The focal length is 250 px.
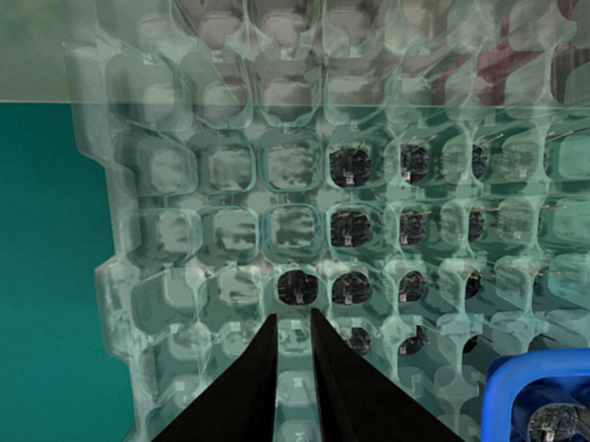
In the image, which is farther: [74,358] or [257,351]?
[74,358]

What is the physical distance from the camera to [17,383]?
145mm

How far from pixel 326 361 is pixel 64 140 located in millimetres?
167

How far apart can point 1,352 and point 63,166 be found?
11.8 cm

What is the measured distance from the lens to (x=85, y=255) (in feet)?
0.454

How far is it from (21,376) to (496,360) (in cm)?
25.8

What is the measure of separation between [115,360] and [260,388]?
0.134m

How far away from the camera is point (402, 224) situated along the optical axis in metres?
0.135

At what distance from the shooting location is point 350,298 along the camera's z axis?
0.452 feet

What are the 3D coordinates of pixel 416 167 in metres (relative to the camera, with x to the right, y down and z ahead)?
(0.063, -0.028, 0.132)

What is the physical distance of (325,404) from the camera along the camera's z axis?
8.3 cm

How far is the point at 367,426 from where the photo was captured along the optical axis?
0.141ft

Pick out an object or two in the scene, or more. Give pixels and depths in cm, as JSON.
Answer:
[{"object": "housing", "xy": [524, 405], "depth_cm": 11.1}, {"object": "circuit board", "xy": [352, 235], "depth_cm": 13.6}, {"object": "black component", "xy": [415, 157], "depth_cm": 13.3}]

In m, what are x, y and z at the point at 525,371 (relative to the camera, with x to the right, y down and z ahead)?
(0.086, 0.057, 0.094)

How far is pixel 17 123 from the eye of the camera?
0.430ft

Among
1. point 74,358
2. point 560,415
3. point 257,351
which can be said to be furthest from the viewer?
point 74,358

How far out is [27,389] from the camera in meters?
0.146

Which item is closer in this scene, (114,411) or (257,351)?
(257,351)
